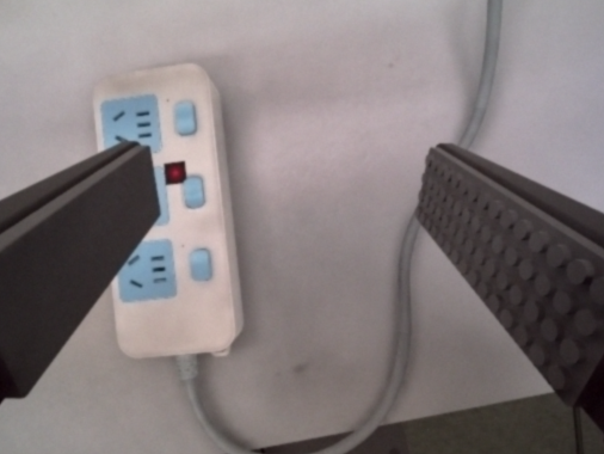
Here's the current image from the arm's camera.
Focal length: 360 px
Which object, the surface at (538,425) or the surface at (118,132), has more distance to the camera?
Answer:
surface at (538,425)
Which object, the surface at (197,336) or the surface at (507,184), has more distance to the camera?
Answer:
surface at (197,336)
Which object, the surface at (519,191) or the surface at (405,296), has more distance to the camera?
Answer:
surface at (405,296)
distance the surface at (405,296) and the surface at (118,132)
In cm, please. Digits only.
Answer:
19.3
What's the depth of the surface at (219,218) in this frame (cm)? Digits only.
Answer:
20.0
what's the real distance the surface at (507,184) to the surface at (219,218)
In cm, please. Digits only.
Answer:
15.7
